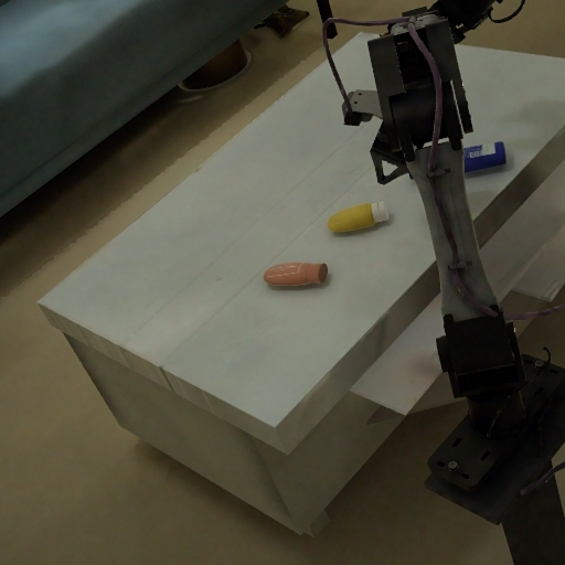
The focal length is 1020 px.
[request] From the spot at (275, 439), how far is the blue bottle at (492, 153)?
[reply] 0.58 meters
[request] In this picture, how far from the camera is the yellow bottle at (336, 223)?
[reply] 1.62 meters
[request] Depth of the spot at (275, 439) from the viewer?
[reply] 1.38 meters
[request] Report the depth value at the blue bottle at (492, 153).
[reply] 1.61 meters
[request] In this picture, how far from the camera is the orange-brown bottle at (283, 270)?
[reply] 1.56 meters
